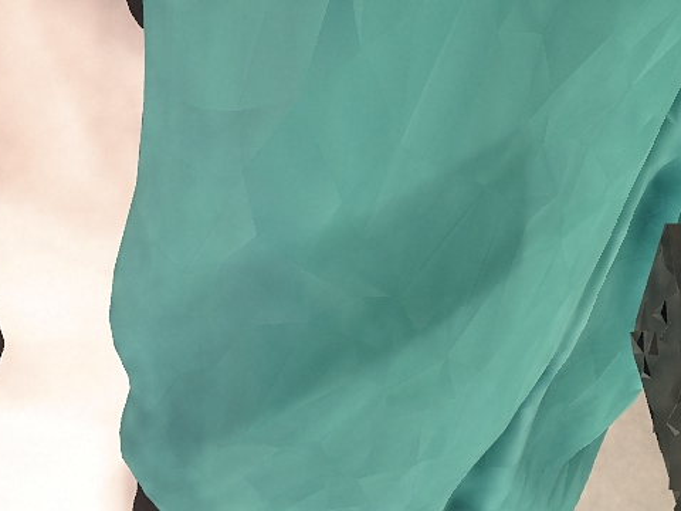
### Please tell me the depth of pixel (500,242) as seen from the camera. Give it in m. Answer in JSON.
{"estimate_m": 0.130}

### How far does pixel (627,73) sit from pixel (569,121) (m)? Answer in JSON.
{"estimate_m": 0.014}

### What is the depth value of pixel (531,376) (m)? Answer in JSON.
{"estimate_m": 0.165}

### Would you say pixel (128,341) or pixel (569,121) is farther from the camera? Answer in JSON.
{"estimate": "pixel (569,121)"}

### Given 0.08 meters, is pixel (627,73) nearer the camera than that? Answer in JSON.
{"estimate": false}

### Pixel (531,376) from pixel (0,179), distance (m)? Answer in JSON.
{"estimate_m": 0.109}

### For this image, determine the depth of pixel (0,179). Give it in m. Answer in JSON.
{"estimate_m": 0.191}

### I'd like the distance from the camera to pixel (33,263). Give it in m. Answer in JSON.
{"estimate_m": 0.204}

